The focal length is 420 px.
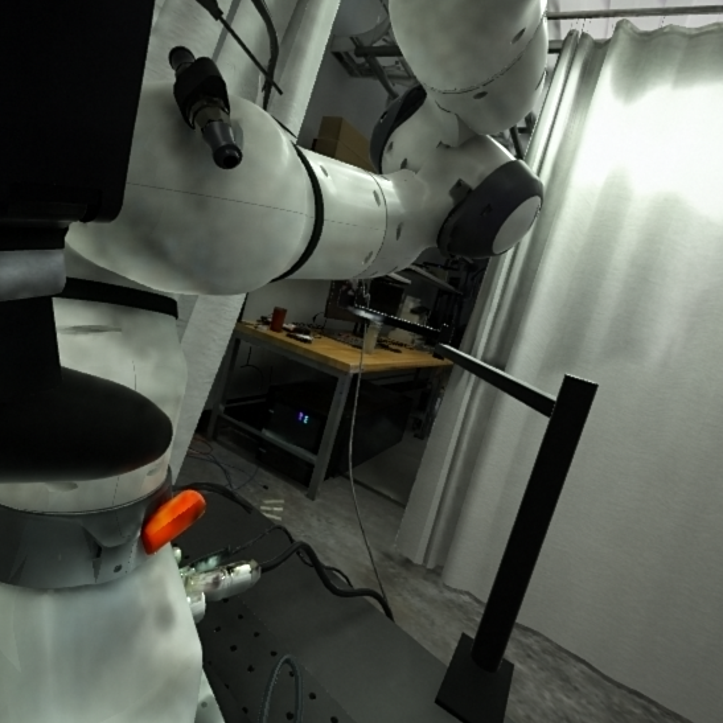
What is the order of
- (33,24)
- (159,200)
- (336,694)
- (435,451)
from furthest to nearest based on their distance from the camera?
(435,451) > (336,694) > (159,200) > (33,24)

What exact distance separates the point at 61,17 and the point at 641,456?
1.950 m

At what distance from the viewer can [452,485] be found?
194.6 cm

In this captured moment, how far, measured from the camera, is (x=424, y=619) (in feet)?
5.613

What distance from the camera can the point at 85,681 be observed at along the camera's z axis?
0.229 meters

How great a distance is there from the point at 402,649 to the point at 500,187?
0.481 m

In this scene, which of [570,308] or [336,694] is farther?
[570,308]

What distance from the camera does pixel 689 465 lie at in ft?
5.010

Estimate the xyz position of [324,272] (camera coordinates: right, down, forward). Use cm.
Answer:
(-3.2, -7.9, 36.7)

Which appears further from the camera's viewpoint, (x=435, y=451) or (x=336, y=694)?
(x=435, y=451)

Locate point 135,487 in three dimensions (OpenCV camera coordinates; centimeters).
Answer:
(-14.3, 7.8, 27.2)

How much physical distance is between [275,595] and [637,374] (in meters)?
1.634

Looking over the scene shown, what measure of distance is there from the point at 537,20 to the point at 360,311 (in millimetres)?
746

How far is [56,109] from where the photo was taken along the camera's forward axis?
7.1 cm

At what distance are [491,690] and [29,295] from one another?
0.521m

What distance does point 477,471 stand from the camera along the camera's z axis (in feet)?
6.103

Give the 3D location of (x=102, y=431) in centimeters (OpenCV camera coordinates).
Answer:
(-8.8, 2.3, 14.6)

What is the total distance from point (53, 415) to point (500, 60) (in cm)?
35.5

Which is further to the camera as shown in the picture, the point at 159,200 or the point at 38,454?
the point at 159,200

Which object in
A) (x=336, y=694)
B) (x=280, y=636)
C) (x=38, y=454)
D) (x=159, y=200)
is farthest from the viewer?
(x=280, y=636)

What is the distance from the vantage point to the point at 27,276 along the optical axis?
0.300 feet

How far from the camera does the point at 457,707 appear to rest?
1.327 ft

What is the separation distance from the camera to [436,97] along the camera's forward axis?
35.0 centimetres
